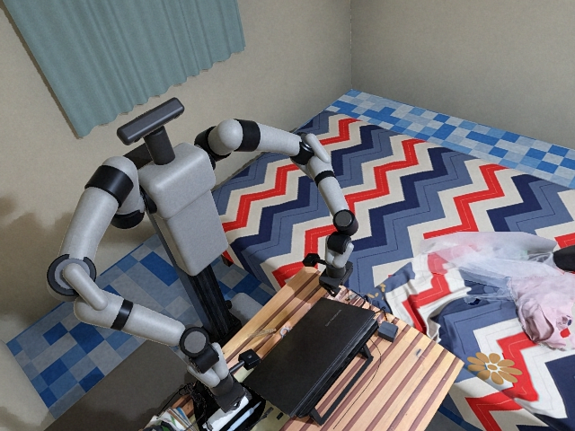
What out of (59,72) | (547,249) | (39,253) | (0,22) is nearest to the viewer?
(547,249)

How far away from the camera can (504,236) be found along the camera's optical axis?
167.1 centimetres

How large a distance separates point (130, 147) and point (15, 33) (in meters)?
0.765

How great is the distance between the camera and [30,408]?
1.690m

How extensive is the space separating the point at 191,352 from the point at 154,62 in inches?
69.67

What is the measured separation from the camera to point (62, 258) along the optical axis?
80.7 centimetres

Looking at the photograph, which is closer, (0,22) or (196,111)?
(0,22)

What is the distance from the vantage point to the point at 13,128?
6.074 feet

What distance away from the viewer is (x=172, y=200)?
106.3 cm

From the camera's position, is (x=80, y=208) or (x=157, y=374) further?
(x=157, y=374)

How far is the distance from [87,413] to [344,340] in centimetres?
89.7

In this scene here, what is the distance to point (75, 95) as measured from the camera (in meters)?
1.956

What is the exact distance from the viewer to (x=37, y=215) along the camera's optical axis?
2.086 m

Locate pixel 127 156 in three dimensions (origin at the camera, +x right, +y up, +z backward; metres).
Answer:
(-0.468, 0.172, -1.186)

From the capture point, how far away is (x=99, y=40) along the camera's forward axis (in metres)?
1.911

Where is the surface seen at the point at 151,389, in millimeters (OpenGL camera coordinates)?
(-452, -577, -1349)

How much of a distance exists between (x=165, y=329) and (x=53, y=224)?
1.655m
